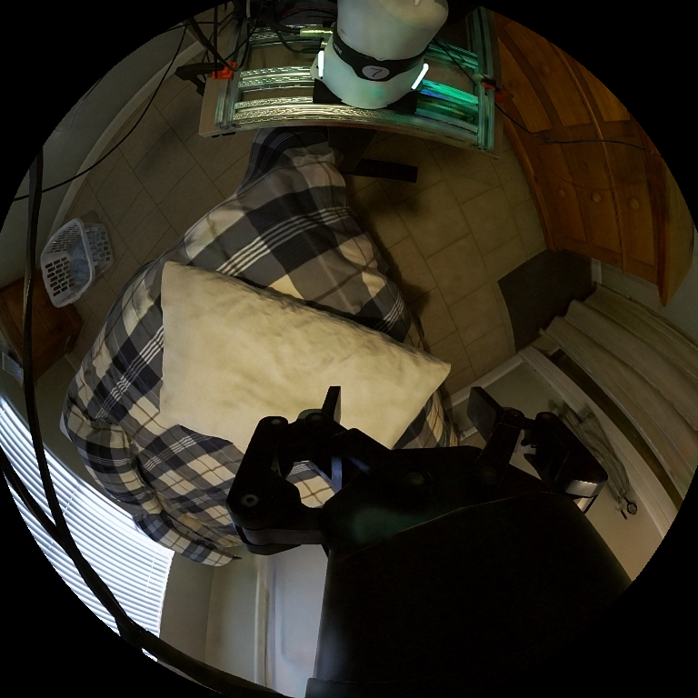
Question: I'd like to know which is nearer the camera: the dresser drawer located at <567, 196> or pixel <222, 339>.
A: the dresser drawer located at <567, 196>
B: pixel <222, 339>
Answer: B

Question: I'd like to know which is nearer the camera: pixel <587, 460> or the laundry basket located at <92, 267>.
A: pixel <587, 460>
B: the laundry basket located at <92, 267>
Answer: A

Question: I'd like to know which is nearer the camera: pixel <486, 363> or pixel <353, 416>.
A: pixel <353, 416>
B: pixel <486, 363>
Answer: A

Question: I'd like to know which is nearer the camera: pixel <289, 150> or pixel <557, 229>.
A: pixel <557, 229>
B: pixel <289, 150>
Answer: B

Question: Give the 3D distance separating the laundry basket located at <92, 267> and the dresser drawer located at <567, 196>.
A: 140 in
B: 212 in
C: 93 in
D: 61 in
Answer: C

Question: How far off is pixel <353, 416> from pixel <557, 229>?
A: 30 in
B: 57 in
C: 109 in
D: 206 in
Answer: B

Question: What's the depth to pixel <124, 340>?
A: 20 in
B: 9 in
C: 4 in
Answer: A

